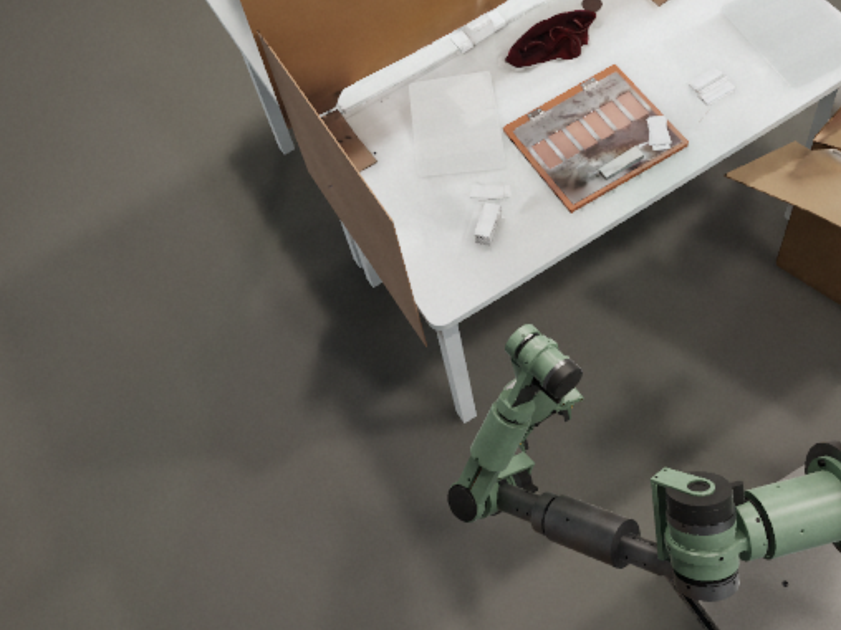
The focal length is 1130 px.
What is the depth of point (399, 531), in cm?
297.1
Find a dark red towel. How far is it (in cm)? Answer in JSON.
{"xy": [528, 50], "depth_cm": 271.0}
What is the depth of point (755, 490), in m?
1.534
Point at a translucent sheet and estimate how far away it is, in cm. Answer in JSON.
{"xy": [816, 43], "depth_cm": 257.5}
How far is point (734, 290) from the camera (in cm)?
311.0
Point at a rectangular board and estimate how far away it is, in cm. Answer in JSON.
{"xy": [588, 176], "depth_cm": 251.5}
